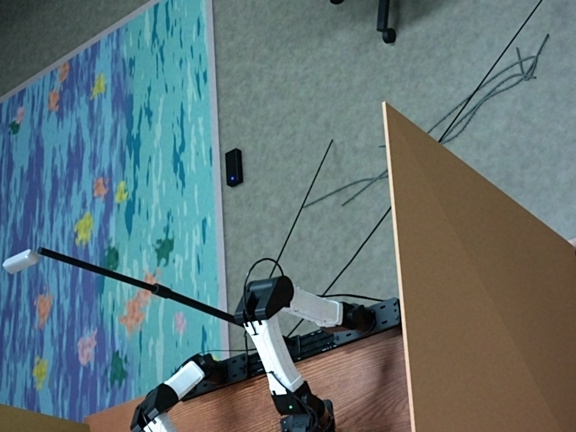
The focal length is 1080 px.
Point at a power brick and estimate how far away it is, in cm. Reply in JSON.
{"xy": [234, 178], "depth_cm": 428.7}
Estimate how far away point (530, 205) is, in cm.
340.5
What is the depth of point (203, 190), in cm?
442.5
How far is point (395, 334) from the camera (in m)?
2.667
